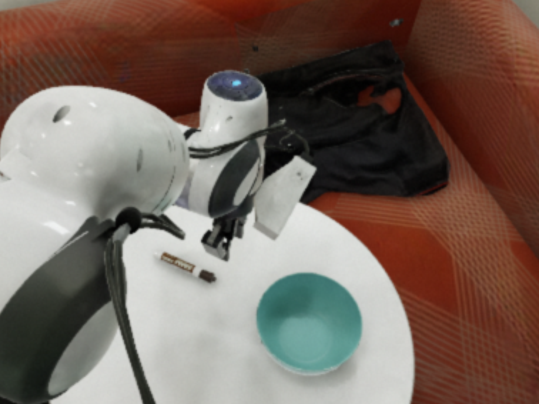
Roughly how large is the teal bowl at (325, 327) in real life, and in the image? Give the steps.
Real size ≈ 16.9 cm
Edge pixels: (270, 285), (346, 360)
Size in the image = sqrt((346 - 270)^2 + (360 - 285)^2) = 107 px
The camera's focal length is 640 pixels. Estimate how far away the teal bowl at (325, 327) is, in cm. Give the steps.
Depth = focal length * real size / size in the image = 640 * 16.9 / 107 = 101.1 cm
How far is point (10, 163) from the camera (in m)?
0.42
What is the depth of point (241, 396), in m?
1.02
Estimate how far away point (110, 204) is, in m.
0.45
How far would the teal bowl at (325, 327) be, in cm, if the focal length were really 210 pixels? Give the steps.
Depth = focal length * real size / size in the image = 210 * 16.9 / 107 = 33.2 cm
